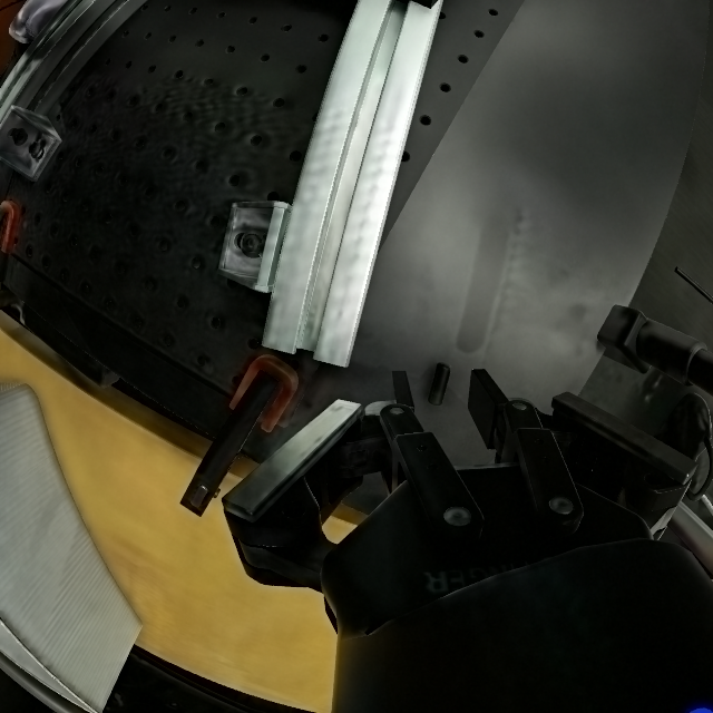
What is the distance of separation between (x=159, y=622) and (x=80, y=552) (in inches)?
6.00

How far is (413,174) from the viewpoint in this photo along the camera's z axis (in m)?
0.166

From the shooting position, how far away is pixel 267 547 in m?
0.076

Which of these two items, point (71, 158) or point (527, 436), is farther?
point (71, 158)

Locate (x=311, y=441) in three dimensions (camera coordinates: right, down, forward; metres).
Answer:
(-0.013, 0.024, 0.100)

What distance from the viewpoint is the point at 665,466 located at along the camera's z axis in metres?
0.073

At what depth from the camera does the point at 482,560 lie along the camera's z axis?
6.3 centimetres

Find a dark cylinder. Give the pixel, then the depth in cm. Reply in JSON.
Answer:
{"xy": [445, 368], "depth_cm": 19.4}

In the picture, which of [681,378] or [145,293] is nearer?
[681,378]

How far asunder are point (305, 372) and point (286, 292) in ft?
0.200

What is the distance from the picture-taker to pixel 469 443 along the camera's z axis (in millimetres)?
215

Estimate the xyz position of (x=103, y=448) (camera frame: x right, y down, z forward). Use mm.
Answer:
(-222, 81, 251)

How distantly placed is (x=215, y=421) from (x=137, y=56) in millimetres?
262

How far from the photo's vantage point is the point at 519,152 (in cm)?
17.0

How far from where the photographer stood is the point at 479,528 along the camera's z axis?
6.5 cm

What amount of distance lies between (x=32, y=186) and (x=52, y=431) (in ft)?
0.736

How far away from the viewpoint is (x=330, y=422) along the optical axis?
11.0cm

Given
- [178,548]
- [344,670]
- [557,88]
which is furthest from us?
[178,548]
